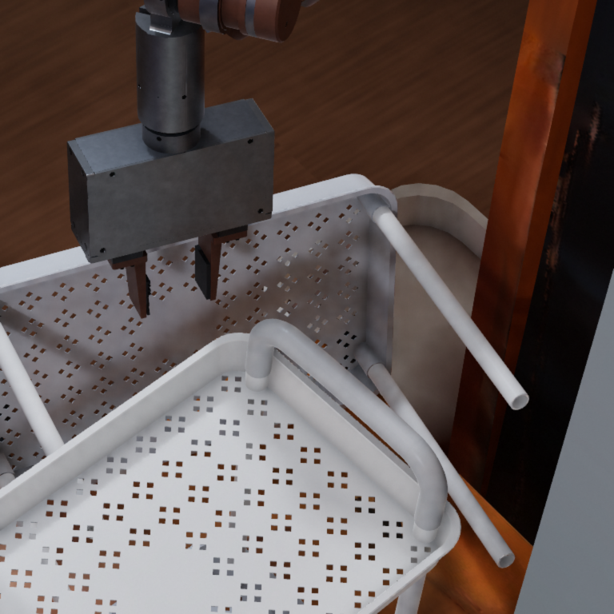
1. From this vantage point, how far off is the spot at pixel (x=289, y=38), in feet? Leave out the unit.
10.8
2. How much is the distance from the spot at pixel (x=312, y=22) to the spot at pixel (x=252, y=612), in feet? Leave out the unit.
5.7
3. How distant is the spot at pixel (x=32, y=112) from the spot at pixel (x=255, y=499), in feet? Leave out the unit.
4.9
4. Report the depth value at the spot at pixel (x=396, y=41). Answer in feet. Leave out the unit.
10.8
